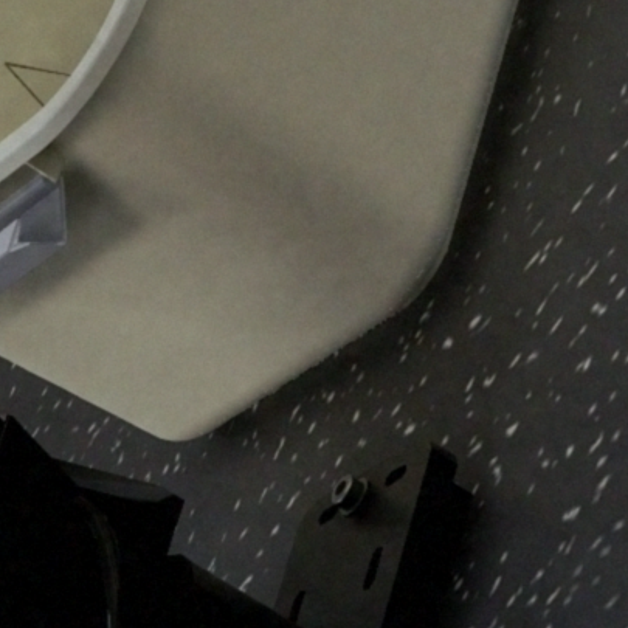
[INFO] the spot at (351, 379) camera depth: 141 cm
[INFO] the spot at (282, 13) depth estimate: 137 cm
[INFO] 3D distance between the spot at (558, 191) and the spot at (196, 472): 20 cm
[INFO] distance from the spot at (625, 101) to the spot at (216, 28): 13 cm
